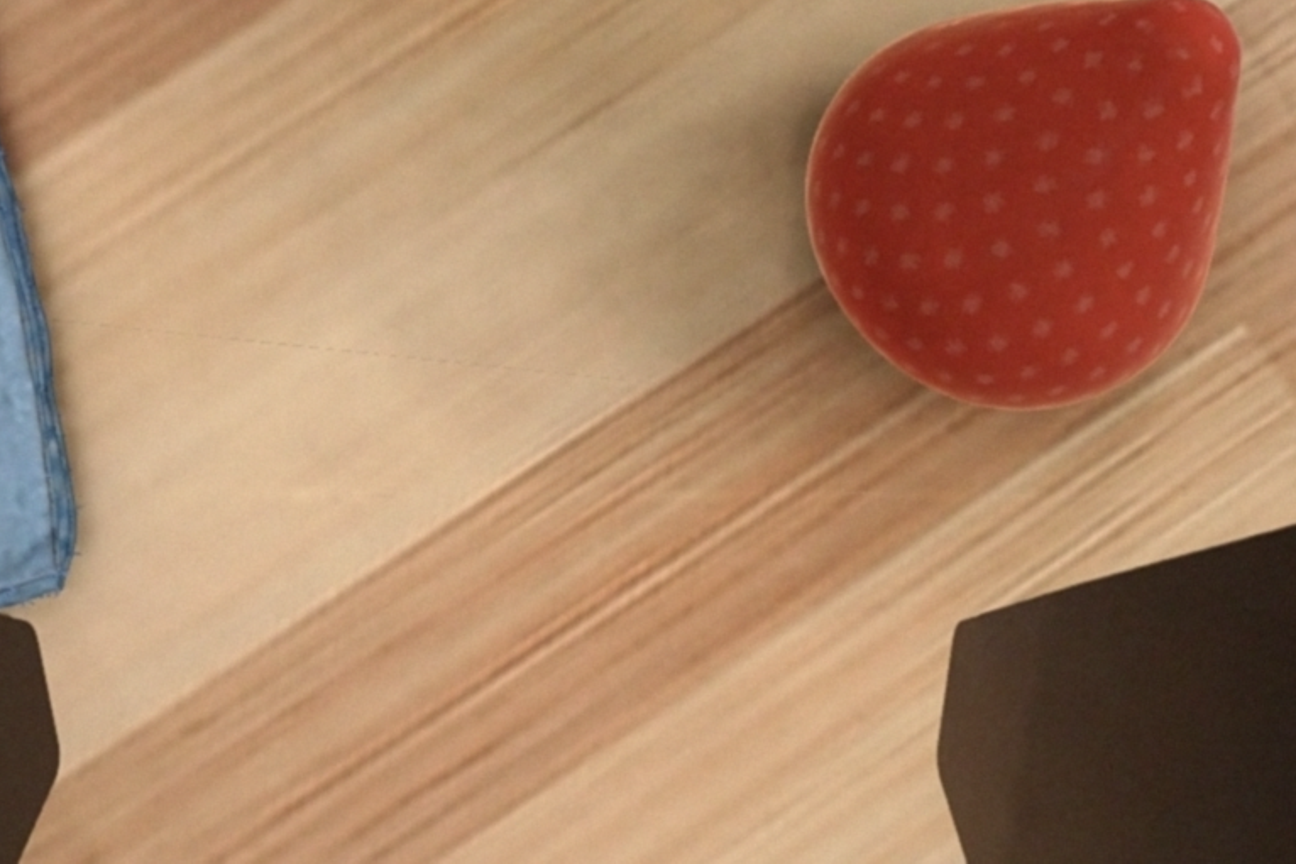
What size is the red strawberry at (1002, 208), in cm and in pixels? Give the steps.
Actual size ≈ 3.8 cm
Endpoints: (809, 225), (1224, 190)
Apparent size = sqrt((1224 - 809)^2 + (225 - 190)^2) = 416 px
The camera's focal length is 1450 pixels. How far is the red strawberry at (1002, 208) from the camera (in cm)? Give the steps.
Depth = focal length * actual size / apparent size = 1450 * 3.8 / 416 = 13.2 cm
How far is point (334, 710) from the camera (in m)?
0.165
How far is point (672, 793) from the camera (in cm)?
16.5
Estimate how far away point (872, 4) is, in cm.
16.9
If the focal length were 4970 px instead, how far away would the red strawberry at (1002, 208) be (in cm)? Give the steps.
Depth = focal length * actual size / apparent size = 4970 * 3.8 / 416 = 45.4 cm
